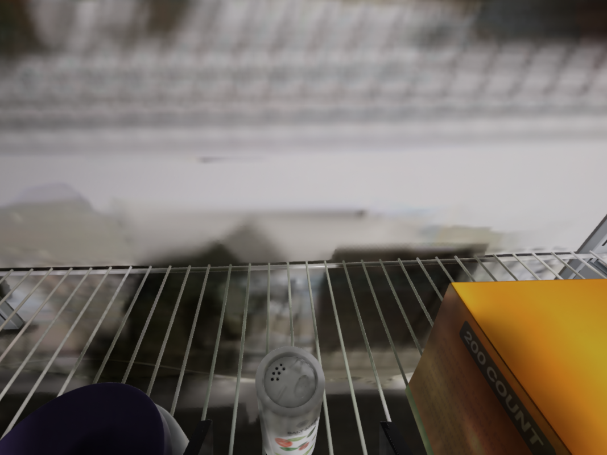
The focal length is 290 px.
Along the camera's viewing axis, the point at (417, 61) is 269 mm out.
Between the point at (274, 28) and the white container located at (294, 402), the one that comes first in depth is the white container located at (294, 402).
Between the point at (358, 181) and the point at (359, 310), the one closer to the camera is the point at (358, 181).
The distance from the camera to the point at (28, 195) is 311 mm.
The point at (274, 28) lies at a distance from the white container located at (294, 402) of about 277 mm.
